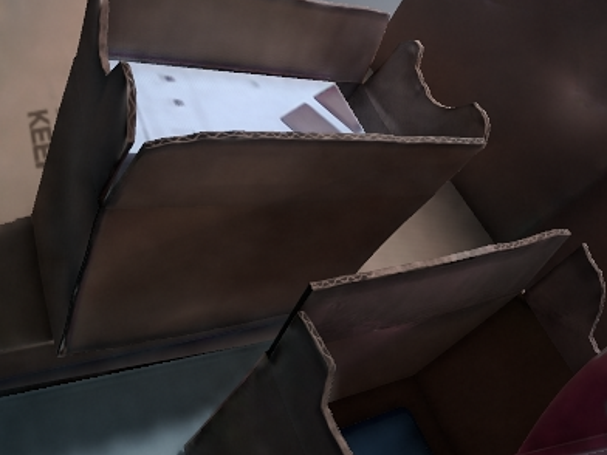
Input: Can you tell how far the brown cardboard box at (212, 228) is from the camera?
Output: about 30.6 cm
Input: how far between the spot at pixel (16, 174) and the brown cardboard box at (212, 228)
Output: about 19.9 cm
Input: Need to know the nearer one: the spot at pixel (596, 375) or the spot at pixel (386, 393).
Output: the spot at pixel (596, 375)
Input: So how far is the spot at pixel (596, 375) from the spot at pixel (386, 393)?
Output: about 29.3 cm
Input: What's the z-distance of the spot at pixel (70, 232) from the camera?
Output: about 30.9 cm
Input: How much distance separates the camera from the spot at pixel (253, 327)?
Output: about 48.9 cm
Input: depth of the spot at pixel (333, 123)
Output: about 36.8 cm
